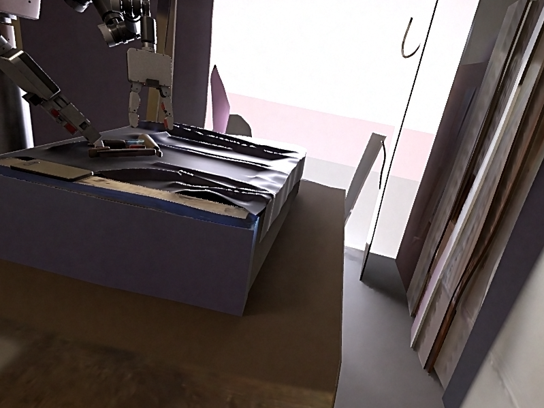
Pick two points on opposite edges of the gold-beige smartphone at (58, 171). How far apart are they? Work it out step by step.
Physical size ≈ 17.4 cm
Edge pixels: (17, 162), (85, 177)
Size in pixels = √((85 − 17)² + (177 − 162)²) = 70 px
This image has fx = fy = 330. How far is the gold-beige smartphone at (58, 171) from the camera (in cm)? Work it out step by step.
Depth = focal length × physical size ÷ size in pixels = 330 × 17.4 ÷ 70 = 82.0 cm
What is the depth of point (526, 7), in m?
1.654
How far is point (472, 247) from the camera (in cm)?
164.8
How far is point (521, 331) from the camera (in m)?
1.281
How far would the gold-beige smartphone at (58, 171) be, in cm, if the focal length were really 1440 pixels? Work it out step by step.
Depth = focal length × physical size ÷ size in pixels = 1440 × 17.4 ÷ 70 = 357.9 cm
